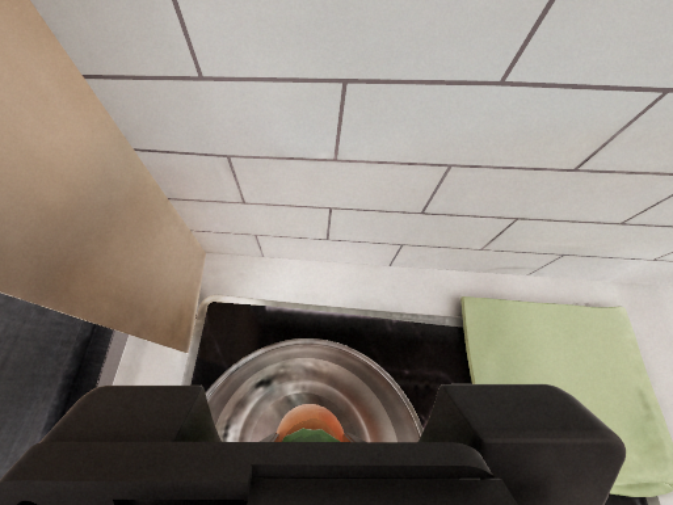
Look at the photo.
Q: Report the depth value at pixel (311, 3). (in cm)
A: 8.4 centimeters
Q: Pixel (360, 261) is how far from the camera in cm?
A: 23.5 centimeters
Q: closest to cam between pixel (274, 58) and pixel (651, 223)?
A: pixel (274, 58)
